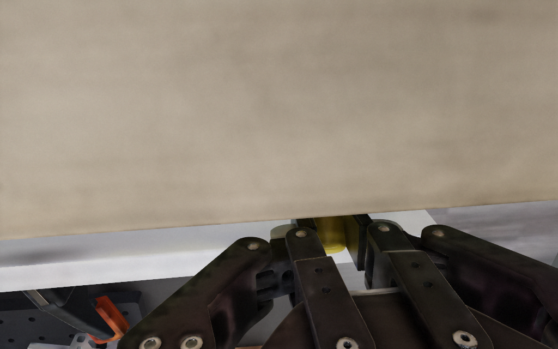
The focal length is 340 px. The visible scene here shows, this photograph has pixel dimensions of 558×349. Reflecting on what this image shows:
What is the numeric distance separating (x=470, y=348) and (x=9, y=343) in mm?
375

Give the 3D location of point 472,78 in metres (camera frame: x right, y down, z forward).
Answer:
(0.053, -0.026, 0.091)

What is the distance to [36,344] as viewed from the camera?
0.297 m

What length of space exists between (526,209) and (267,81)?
1504 millimetres

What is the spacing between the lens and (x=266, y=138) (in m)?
0.094

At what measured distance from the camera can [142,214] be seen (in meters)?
0.102

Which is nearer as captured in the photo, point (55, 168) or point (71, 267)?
point (55, 168)

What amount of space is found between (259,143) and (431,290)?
0.061 metres

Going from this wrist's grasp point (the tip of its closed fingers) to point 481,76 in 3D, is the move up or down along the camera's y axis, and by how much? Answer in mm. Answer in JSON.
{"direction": "up", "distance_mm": 46}

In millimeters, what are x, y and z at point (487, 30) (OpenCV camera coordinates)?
(53, -37, 86)

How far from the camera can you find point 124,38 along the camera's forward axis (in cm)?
7.8

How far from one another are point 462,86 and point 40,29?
0.348 ft

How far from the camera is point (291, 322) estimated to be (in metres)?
0.087

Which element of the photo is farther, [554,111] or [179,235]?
[179,235]

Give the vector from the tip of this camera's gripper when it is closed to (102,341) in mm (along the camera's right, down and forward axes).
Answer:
(-174, 124, 115)

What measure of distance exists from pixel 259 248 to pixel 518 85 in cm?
9.3

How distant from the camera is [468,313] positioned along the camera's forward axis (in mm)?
80

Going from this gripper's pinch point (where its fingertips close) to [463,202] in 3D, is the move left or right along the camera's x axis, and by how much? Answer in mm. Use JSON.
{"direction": "right", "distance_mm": 40}

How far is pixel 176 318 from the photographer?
8.8 cm

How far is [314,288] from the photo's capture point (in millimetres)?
90

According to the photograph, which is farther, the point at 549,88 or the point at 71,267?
the point at 71,267

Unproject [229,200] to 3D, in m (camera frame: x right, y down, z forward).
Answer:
(-0.015, 0.008, 0.103)

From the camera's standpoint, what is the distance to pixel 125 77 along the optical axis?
3.25 inches

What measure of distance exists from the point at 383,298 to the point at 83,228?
0.092 m

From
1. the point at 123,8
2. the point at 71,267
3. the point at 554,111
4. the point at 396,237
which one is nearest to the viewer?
the point at 123,8

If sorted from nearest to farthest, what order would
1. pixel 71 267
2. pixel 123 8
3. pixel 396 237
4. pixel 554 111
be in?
pixel 123 8 → pixel 554 111 → pixel 396 237 → pixel 71 267

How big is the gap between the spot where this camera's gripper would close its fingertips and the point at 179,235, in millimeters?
81
